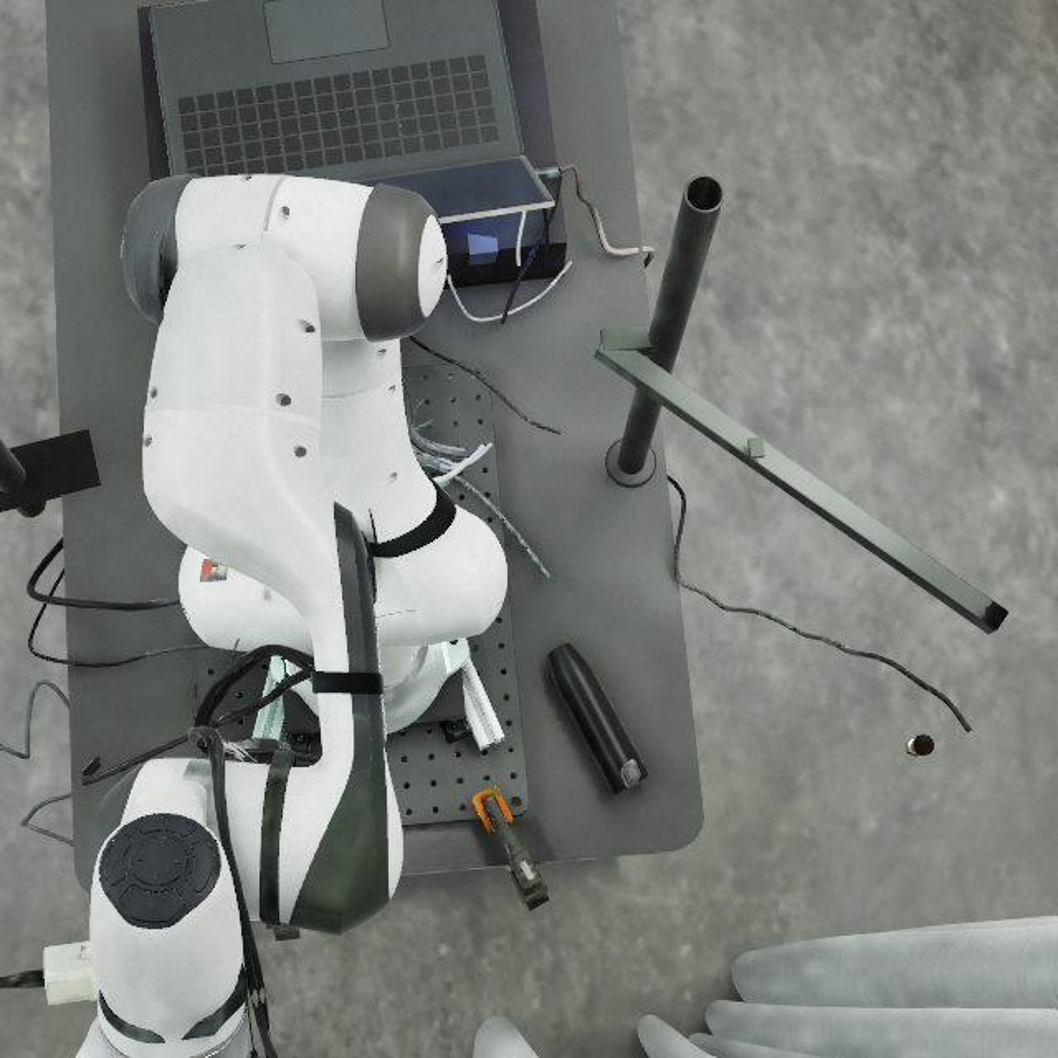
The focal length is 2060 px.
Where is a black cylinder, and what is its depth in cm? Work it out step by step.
Position in the image: (599, 728)
Opposite edges: (556, 648), (633, 786)
Size in pixels = √((633 − 556)² + (786 − 648)²) = 158 px
Physical size ≈ 15.4 cm
Depth = focal length × physical size ÷ size in pixels = 2060 × 15.4 ÷ 158 = 200.8 cm
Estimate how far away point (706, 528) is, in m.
2.933
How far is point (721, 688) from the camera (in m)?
2.872
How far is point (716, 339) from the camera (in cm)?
300.9
